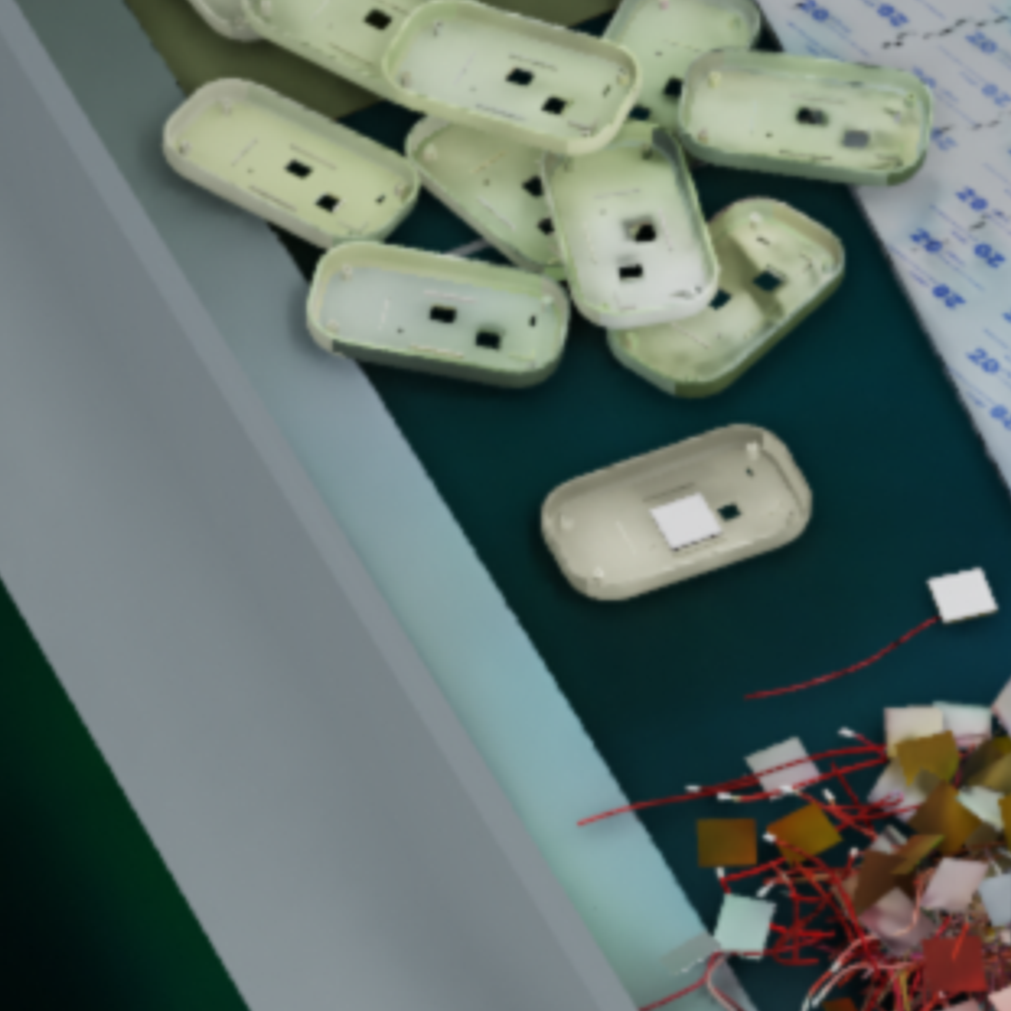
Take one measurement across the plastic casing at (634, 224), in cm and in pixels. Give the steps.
Physical span ≈ 6.0 cm
Endpoints: (557, 247), (700, 206)
Span in pixels = √((700 − 557)² + (247 − 206)²) = 149 px
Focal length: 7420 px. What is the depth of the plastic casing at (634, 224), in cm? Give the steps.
Depth = focal length × physical span / span in pixels = 7420 × 6.0 / 149 = 298.8 cm
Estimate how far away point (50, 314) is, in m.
2.08
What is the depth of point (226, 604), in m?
2.01
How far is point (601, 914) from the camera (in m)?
2.65
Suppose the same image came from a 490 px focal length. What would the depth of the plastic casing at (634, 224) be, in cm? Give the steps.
Depth = focal length × physical span / span in pixels = 490 × 6.0 / 149 = 19.7 cm
